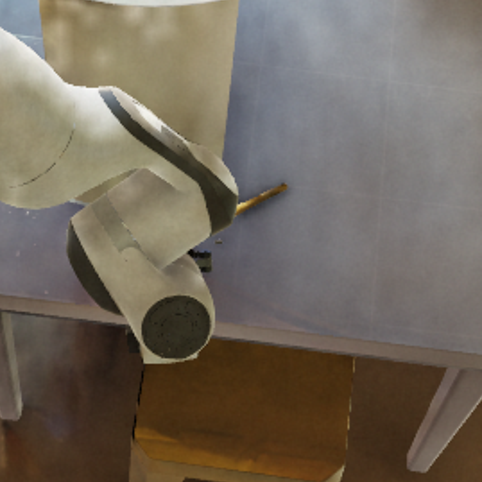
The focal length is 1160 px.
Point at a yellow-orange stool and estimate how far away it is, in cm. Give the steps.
Pixel: (303, 439)
Endpoints: (132, 427), (345, 457)
Size in pixels = √((345 - 132)² + (457 - 427)²) = 215 px
Actual size ≈ 30.3 cm
Distance from the camera = focal length · actual size / size in pixels = 1160 · 30.3 / 215 = 163.5 cm
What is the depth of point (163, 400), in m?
1.65
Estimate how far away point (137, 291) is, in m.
1.12
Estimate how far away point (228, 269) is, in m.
1.47
